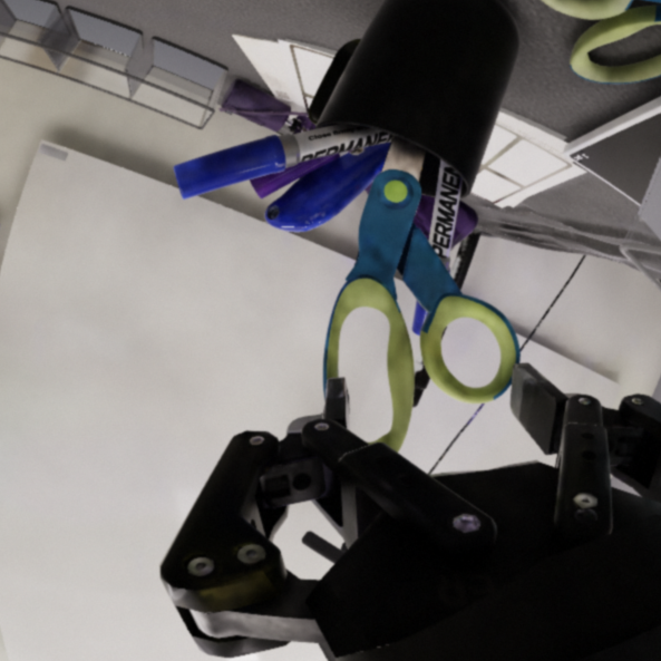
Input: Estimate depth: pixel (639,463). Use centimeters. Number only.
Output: 10.8
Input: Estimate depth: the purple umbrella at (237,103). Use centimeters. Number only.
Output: 40.4
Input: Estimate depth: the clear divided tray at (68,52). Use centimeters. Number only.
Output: 29.4
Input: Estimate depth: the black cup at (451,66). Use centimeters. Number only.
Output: 14.6
